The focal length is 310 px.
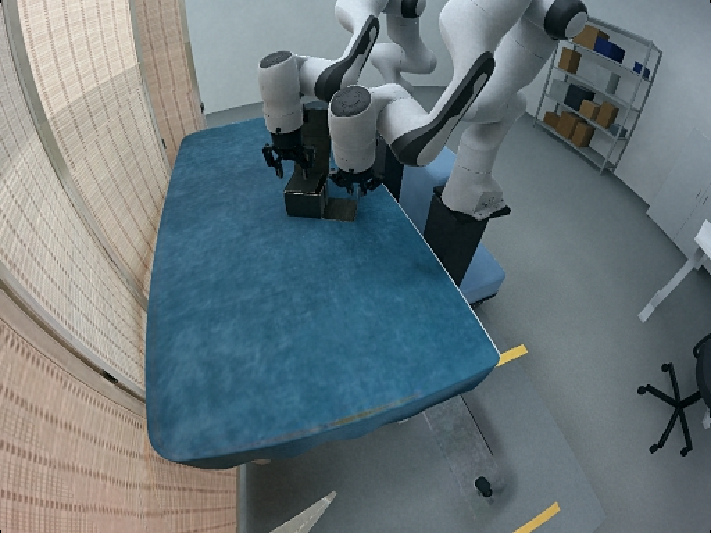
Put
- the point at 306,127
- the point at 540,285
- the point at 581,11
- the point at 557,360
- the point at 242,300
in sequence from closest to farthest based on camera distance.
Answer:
the point at 581,11
the point at 242,300
the point at 306,127
the point at 557,360
the point at 540,285

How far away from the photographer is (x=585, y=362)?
4.188 feet

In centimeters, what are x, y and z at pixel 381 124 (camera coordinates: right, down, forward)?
(4.7, -25.8, 51.0)

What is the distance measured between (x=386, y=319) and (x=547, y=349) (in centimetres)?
122.5

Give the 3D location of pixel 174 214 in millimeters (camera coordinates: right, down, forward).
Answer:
(-581, -167, 851)

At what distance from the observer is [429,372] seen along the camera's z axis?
559mm

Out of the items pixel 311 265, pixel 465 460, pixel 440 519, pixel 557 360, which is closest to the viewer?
pixel 311 265

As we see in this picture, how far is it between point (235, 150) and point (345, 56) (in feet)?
2.42

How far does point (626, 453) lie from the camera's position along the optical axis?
908 mm

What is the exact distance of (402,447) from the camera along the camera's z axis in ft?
3.49

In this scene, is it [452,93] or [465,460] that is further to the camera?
[465,460]

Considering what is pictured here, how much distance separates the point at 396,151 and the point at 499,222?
175.7cm

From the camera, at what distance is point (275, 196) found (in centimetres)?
90.7

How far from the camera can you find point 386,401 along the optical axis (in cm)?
52.0

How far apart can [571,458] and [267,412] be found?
1390 mm

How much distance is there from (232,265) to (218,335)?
195mm

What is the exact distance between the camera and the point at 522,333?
1410 millimetres

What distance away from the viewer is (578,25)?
303 mm

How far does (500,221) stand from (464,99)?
1791 mm

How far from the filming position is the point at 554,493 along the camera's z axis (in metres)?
0.86

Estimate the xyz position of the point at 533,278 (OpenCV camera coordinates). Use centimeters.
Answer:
(109.9, 7.3, 165.9)

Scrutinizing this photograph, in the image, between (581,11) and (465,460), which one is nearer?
(581,11)

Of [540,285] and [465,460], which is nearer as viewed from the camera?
[465,460]
